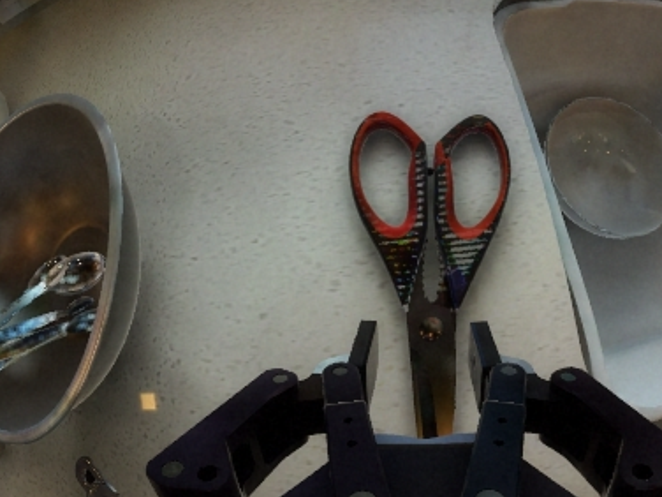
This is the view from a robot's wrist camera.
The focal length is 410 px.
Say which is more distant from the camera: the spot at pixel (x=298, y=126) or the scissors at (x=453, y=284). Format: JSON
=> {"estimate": "spot at pixel (x=298, y=126)"}
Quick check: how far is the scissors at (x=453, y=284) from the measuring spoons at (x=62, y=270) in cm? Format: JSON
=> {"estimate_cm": 25.1}
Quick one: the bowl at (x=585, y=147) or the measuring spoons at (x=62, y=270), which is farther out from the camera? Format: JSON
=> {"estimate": "bowl"}
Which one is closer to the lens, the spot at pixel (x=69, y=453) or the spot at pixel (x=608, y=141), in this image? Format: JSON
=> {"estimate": "spot at pixel (x=69, y=453)"}
